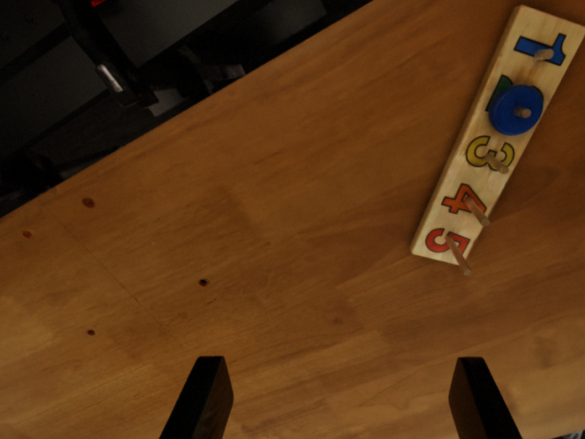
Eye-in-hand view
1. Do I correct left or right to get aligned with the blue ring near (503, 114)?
right
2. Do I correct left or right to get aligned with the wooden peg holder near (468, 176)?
right
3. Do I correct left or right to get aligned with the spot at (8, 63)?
left
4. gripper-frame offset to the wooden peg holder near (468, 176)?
0.112 m right; 0.012 m down; 0.180 m forward
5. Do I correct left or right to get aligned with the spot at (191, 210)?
left
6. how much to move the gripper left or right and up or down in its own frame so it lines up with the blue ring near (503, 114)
0.126 m right; 0.042 m up
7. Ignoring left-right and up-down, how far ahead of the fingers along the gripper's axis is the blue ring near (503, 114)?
0.171 m
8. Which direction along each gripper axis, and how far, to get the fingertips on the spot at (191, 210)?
0.141 m left; 0.051 m down; 0.191 m forward
